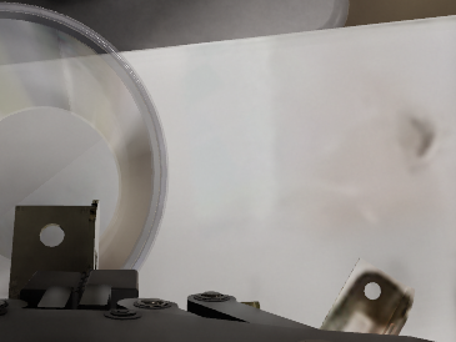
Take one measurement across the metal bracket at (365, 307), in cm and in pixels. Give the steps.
True size ≈ 1.9 cm
Endpoints: (339, 293), (402, 328)
Size in the image = sqrt((402 - 339)^2 + (328 - 293)^2) = 72 px
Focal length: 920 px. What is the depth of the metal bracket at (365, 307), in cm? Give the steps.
Distance from the camera = focal length * true size / size in the image = 920 * 1.9 / 72 = 24.3 cm
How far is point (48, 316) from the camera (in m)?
0.111
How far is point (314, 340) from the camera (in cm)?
10.0
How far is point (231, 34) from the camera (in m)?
0.950
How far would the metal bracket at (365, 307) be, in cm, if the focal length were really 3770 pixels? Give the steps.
Distance from the camera = focal length * true size / size in the image = 3770 * 1.9 / 72 = 99.5 cm
